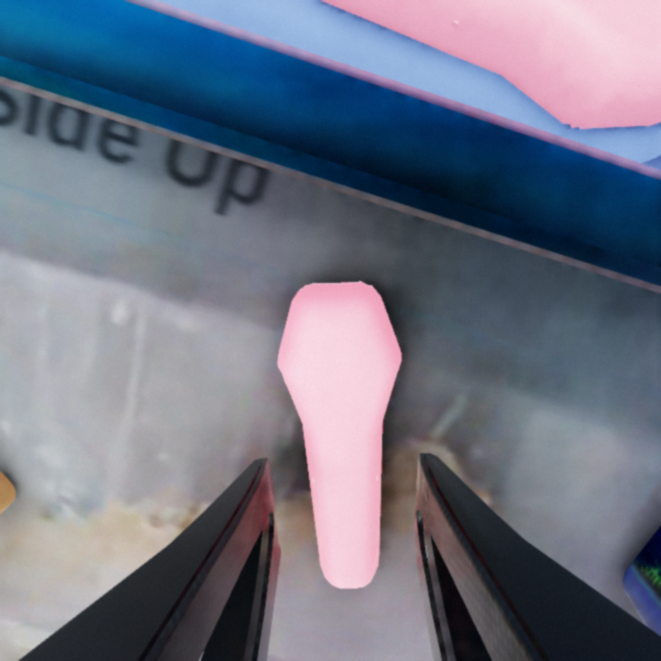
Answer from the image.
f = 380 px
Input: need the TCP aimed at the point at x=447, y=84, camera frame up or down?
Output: up
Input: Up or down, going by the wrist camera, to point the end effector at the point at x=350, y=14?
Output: up
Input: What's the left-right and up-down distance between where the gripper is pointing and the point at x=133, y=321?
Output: 5.0cm left, then 3.5cm up
